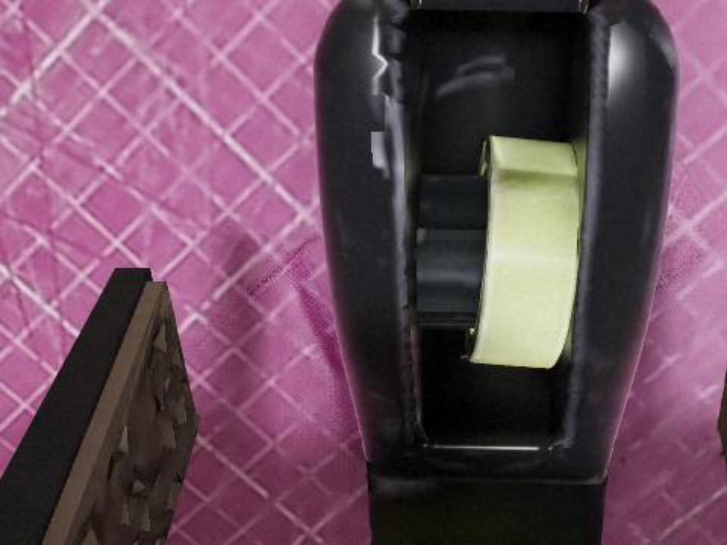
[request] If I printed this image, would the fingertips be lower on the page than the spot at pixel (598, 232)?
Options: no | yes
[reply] yes
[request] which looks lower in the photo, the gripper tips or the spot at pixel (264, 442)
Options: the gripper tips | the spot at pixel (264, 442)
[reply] the spot at pixel (264, 442)
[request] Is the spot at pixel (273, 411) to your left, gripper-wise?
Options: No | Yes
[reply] Yes
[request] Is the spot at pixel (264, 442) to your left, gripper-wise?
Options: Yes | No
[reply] Yes
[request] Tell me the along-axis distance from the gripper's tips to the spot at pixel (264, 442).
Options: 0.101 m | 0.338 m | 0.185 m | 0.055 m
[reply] 0.055 m
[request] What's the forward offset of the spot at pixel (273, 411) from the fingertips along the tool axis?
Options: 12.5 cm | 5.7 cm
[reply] 5.7 cm
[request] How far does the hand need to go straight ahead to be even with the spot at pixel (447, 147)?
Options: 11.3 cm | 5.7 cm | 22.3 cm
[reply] 5.7 cm
